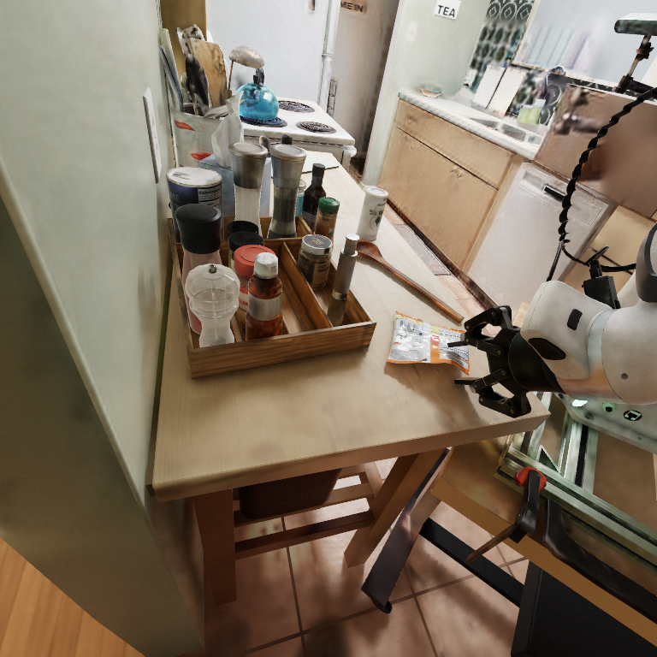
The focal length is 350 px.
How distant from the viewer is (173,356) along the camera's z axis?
1.578 feet

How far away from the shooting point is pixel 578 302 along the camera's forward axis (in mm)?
328

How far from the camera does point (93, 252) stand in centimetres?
24.5

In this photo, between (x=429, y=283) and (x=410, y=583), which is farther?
(x=410, y=583)

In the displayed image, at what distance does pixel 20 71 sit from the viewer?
160 mm

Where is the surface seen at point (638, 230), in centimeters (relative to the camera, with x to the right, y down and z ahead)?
(131.9, -41.7, 149.0)

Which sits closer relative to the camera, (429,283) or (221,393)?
(221,393)

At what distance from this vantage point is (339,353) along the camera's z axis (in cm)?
53.7

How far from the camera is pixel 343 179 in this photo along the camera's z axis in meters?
1.15

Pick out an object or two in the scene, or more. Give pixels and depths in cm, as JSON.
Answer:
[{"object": "clear container", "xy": [218, 304], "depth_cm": 39.8}, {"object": "brown wooden utensil", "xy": [369, 252], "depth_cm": 78.5}, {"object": "white capped sauce bottle", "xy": [257, 320], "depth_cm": 45.3}]

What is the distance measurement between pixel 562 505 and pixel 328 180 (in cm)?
100.0

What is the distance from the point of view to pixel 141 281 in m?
0.40

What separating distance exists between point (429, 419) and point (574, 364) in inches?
7.82

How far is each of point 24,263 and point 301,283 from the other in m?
0.45

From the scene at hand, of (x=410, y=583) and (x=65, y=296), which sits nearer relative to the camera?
(x=65, y=296)

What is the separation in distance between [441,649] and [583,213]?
186.6 cm

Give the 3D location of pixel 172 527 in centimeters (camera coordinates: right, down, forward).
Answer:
(-23.3, 29.7, 52.3)

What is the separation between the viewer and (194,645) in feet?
2.89
